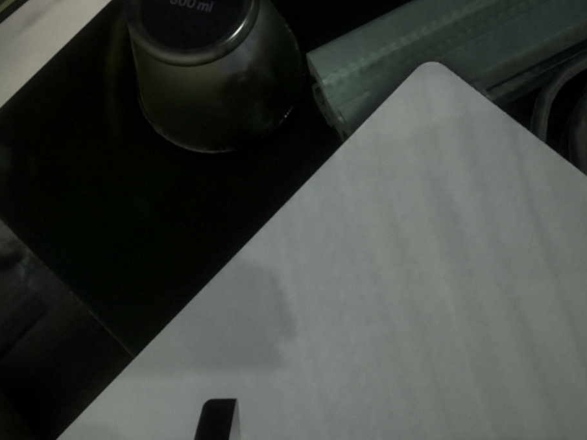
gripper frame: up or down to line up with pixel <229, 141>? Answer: up
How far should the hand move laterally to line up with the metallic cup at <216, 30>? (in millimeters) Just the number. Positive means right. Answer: -64
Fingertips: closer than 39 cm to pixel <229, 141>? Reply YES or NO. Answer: YES
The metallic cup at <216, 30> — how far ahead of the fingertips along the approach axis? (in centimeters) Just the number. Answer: 13.9
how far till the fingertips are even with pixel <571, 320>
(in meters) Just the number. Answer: 0.085
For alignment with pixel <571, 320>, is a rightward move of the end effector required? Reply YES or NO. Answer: YES
